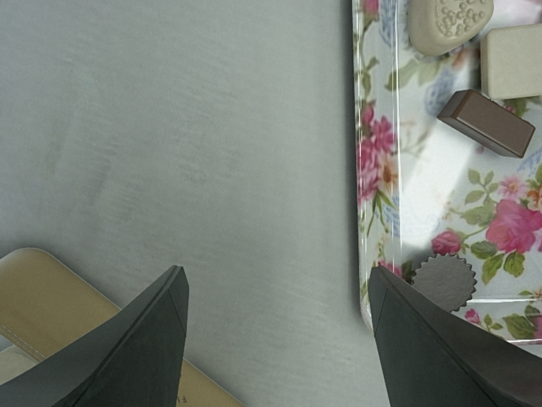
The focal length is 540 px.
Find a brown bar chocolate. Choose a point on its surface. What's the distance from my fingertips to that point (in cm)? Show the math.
Where the fingertips would meet: at (272, 260), depth: about 13.9 cm
Brown bar chocolate: at (467, 109), depth: about 21.2 cm
Forward = object depth - fingertip depth = 21.2 - 13.9 = 7.3 cm
Right of the fingertips: about 7.7 cm
Down from the fingertips: about -5.1 cm
Total distance = sqrt(forward^2 + right^2 + down^2) = sqrt(7.3^2 + 7.7^2 + (-5.1)^2) = 11.8 cm
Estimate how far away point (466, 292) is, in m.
0.236
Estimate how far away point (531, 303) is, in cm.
25.1
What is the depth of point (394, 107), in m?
0.232
